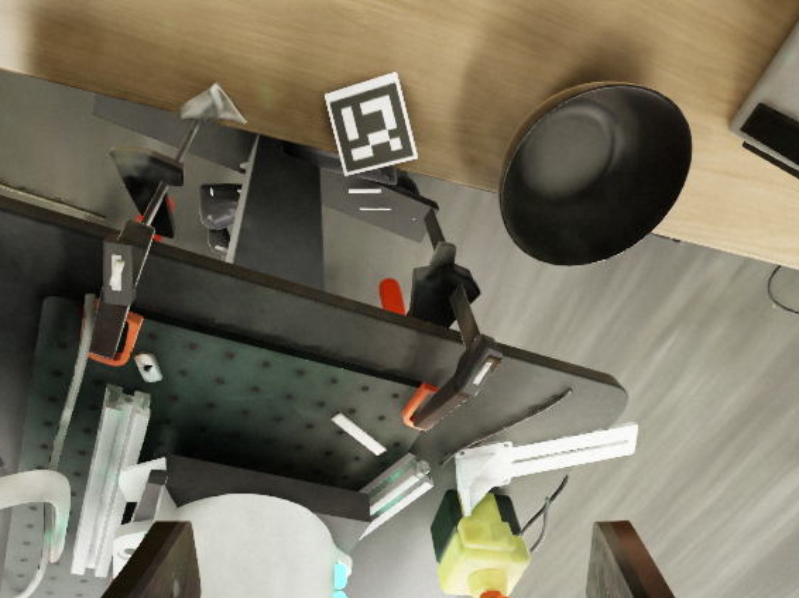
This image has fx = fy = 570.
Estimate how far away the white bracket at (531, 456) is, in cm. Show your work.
Physical size: about 16.0 cm
Endpoints: (457, 485), (617, 424)
Size in pixels = sqrt((617 - 457)^2 + (485 - 424)^2) = 171 px
Distance from the camera = focal length * physical size / size in pixels = 570 * 16.0 / 171 = 53.3 cm
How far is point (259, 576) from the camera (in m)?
0.38
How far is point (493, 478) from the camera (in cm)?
53.2
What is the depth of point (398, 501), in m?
0.48
